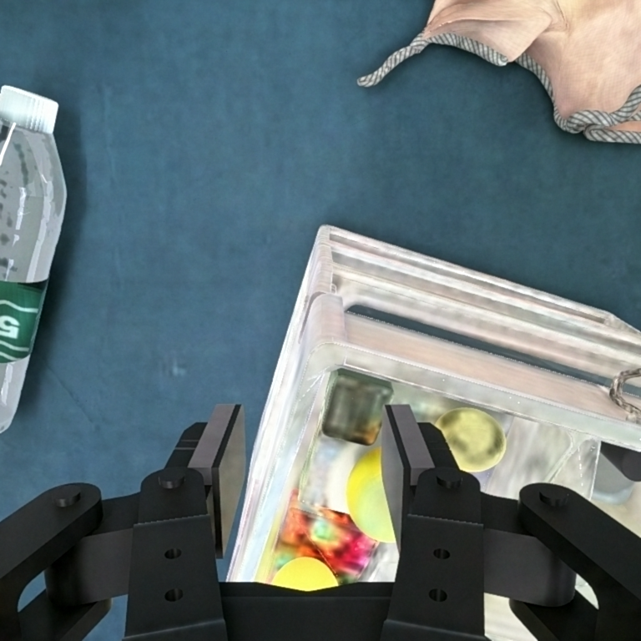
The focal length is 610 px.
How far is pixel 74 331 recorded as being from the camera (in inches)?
16.66

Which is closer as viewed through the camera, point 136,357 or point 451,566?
point 451,566

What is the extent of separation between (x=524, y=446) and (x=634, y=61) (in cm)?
26.3

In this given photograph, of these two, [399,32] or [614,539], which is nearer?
[614,539]

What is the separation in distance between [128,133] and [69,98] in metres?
0.041

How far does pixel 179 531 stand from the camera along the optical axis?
95mm

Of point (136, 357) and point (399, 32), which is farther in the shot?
point (136, 357)

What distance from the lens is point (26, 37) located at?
37.5 cm

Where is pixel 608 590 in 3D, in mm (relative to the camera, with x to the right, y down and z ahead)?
(44, 41, 93)

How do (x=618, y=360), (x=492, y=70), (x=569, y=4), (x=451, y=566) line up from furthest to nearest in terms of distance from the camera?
(x=492, y=70)
(x=569, y=4)
(x=618, y=360)
(x=451, y=566)

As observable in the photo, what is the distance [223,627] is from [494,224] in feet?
1.209

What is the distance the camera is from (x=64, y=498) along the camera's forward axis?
11.0cm

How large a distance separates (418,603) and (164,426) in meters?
0.385

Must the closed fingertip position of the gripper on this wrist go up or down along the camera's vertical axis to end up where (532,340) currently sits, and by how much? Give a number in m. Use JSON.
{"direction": "up", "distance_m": 0.024}

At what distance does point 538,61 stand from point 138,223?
0.272 m

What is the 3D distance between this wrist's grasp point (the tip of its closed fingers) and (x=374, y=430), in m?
0.046

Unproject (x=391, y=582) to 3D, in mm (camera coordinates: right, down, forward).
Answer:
(11, 41, 94)

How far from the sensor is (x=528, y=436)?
0.693 feet

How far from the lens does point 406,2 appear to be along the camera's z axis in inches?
14.54

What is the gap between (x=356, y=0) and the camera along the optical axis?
1.211 ft

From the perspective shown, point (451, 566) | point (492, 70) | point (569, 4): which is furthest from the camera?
point (492, 70)

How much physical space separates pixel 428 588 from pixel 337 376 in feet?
0.382

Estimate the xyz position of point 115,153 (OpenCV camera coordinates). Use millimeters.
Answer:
(-133, -108, 393)

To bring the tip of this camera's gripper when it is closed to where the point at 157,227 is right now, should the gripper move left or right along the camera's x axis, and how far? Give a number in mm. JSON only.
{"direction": "left", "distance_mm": 107}

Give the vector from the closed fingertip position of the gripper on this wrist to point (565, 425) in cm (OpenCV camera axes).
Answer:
(7.5, -0.2, 2.2)

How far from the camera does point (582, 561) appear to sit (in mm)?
98

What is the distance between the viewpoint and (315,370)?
17.5 cm
